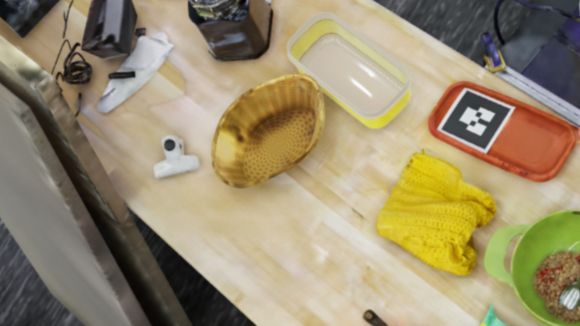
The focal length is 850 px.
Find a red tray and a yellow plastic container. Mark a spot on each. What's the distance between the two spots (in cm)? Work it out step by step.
Red tray: at (495, 122), depth ≈ 143.8 cm
Yellow plastic container: at (358, 63), depth ≈ 155.1 cm
Difference in the image plane ≈ 25.5 cm
Depth difference = 155.1 - 143.8 = 11.3 cm
Distance = √(difference in the image plane² + depth difference²) = √(25.5² + 11.3²) = 27.9 cm
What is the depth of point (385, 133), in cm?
149.3
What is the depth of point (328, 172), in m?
1.499
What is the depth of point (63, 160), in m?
1.537
